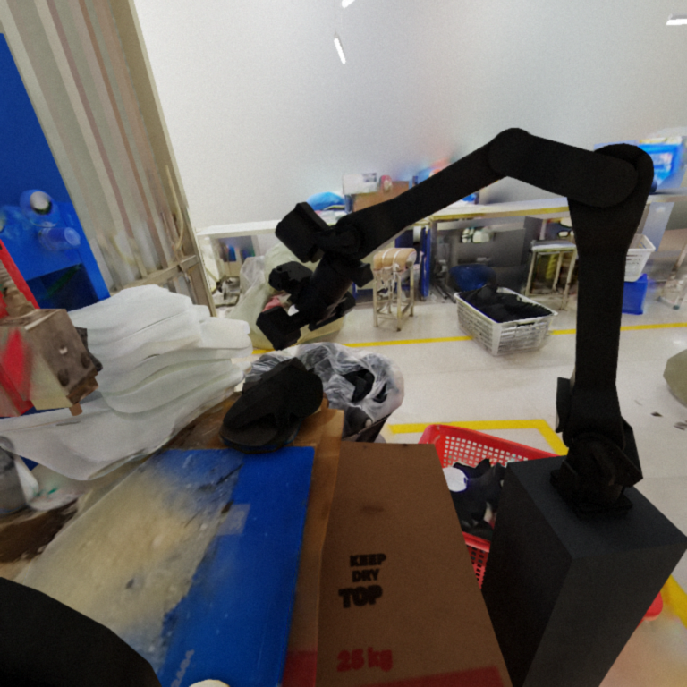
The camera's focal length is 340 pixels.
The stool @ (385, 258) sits 2.328 m from the camera.
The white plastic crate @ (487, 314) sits 2.133 m from the camera.
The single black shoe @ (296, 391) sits 0.619 m from the camera.
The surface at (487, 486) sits 1.052 m from the camera.
